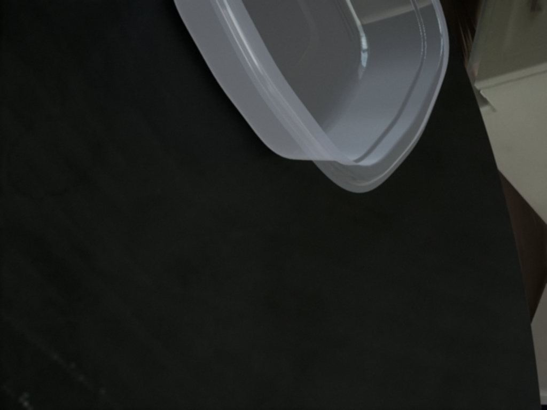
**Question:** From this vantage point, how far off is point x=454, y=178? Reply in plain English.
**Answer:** Point x=454, y=178 is at a depth of 580 millimeters.

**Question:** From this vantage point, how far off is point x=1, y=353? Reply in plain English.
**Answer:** Point x=1, y=353 is at a depth of 324 millimeters.

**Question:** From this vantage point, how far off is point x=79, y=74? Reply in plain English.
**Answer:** Point x=79, y=74 is at a depth of 369 millimeters.

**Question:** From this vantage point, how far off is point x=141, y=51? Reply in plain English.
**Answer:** Point x=141, y=51 is at a depth of 396 millimeters.

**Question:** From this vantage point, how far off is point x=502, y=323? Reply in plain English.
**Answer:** Point x=502, y=323 is at a depth of 598 millimeters.

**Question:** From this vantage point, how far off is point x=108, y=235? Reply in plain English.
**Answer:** Point x=108, y=235 is at a depth of 367 millimeters.

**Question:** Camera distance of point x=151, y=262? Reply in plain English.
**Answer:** The estimated depth of point x=151, y=262 from the camera is 382 millimeters.

